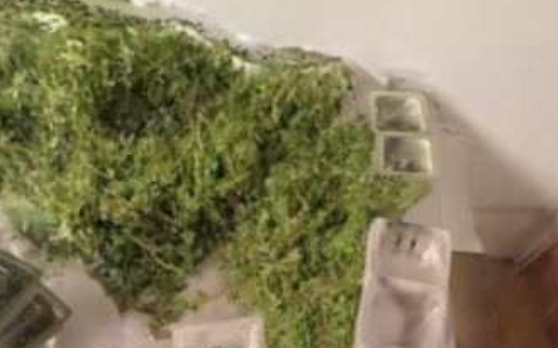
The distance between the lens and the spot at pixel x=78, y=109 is 769 mm.
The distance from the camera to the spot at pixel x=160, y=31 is 926 mm.
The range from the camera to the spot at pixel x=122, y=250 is 778 mm.
